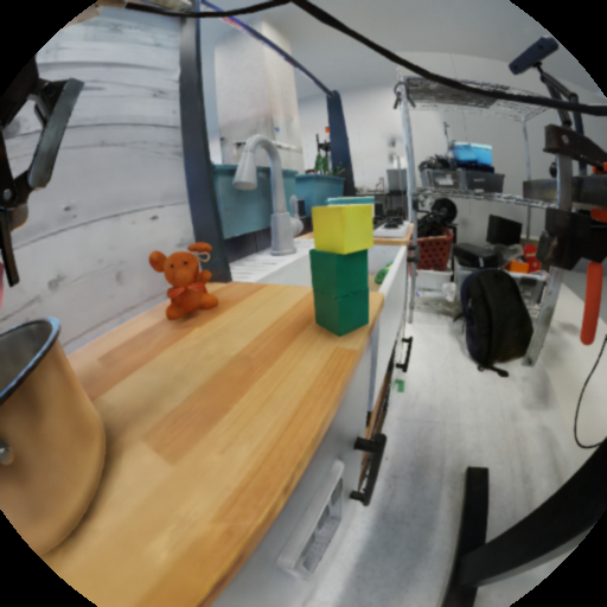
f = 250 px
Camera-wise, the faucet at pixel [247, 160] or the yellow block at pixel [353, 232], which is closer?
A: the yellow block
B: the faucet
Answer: A: the yellow block
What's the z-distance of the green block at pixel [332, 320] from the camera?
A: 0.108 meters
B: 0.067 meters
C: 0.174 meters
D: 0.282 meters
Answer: C: 0.174 meters
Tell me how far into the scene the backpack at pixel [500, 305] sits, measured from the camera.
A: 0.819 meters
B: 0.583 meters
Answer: A: 0.819 meters
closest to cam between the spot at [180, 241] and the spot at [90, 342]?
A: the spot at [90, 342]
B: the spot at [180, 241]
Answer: A: the spot at [90, 342]
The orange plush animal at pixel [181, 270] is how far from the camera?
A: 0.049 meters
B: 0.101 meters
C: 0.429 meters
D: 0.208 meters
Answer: D: 0.208 meters
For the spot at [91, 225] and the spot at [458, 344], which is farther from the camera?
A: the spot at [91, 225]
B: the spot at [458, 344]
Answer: B: the spot at [458, 344]
